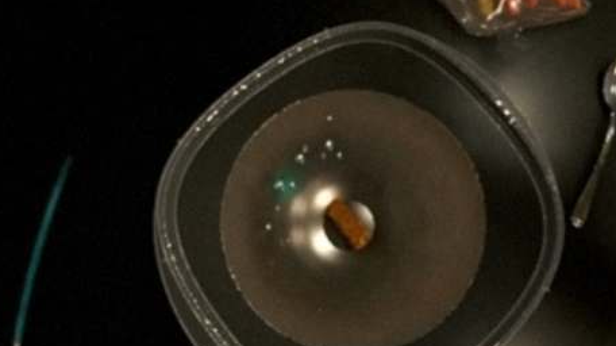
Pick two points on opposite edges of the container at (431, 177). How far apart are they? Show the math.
Real size ≈ 12.8 cm
Opposite edges: (220, 222), (485, 222)
Size in pixels = 485 - 220 = 265 px
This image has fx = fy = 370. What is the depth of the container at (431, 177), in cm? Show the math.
Distance = focal length × real size / size in pixels = 370 × 12.8 / 265 = 17.9 cm
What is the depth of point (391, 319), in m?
0.179
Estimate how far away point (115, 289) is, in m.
0.215
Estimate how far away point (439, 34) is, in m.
0.245
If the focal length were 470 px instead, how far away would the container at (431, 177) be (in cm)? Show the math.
Distance = focal length × real size / size in pixels = 470 × 12.8 / 265 = 22.7 cm
